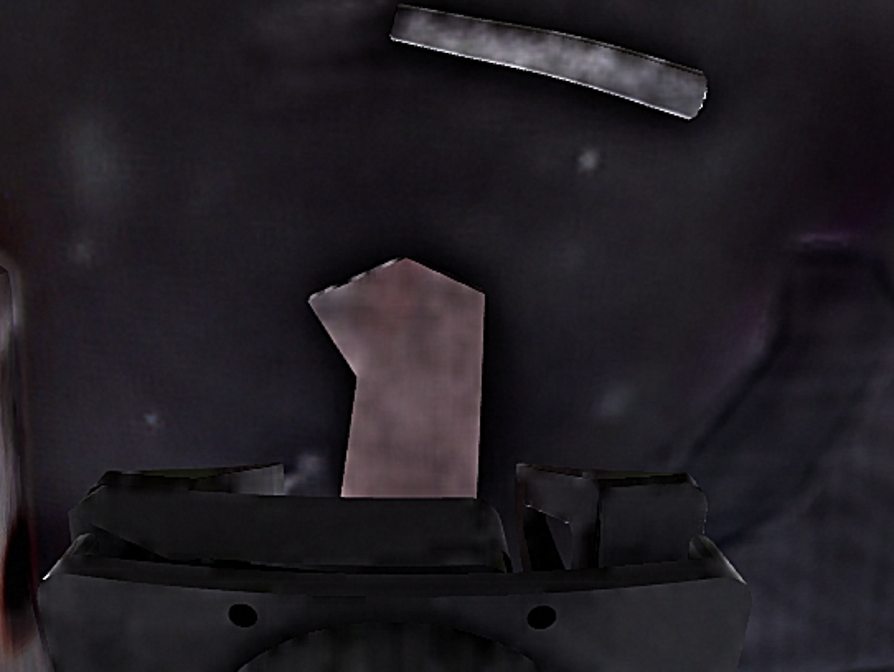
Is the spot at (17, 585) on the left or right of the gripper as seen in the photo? left
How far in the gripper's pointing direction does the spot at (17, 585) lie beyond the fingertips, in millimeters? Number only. 7
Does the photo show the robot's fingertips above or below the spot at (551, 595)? above
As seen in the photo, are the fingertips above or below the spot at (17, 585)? above
